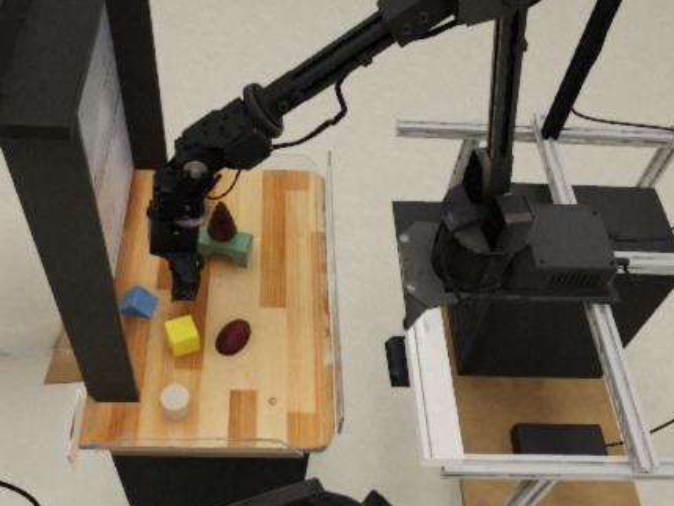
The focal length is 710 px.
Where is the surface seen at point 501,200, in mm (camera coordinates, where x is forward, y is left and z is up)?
(730, -164, 51)

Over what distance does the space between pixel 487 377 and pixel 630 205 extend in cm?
35.5

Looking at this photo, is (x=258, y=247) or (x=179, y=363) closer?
(x=179, y=363)

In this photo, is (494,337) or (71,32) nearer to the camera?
(71,32)

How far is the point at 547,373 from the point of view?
1.203 metres

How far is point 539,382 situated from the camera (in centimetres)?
121.3

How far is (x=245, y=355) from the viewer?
761 millimetres

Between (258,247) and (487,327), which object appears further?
(487,327)

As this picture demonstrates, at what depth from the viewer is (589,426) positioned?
3.696 feet

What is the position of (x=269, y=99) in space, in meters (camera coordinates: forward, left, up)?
(0.592, 0.056, 0.123)

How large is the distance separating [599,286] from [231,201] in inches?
17.65

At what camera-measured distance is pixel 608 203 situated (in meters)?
1.069

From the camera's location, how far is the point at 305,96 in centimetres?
59.2

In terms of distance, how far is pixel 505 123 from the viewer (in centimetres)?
67.6

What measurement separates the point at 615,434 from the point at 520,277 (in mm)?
520

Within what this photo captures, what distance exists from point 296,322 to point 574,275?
311 millimetres

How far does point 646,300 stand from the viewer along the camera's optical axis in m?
1.052
